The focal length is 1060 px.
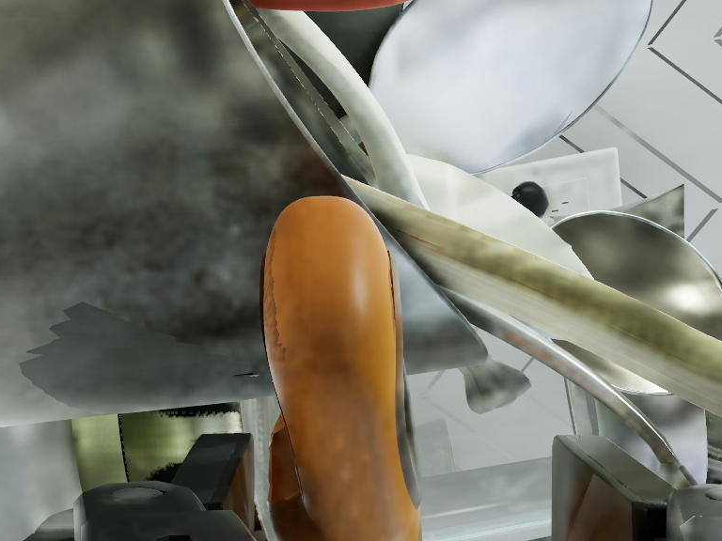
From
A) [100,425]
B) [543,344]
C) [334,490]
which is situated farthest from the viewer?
[100,425]

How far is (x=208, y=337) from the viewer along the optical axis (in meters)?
0.173

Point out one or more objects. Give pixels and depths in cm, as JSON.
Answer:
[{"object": "wooden spatula", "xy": [652, 348], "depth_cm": 14.5}, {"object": "pan", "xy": [320, 261], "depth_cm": 11.4}]

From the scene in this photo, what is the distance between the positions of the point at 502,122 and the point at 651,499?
0.238 metres

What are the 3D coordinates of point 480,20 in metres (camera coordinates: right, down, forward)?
(0.034, -0.072, 0.308)

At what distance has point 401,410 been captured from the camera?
12.1cm

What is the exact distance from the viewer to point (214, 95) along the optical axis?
0.129m

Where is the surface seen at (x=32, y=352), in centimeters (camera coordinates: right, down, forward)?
(-5.5, 1.4, 17.6)

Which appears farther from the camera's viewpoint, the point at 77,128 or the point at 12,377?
the point at 12,377

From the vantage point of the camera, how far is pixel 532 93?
0.335m

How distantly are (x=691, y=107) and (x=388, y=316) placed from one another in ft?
2.987

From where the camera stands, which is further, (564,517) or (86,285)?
(86,285)

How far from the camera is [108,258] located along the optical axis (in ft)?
0.496

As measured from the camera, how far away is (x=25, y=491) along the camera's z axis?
362mm

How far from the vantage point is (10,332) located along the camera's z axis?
0.169 m

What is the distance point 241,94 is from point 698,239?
93.2 cm

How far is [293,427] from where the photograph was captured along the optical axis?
0.118 metres

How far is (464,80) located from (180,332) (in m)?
0.174
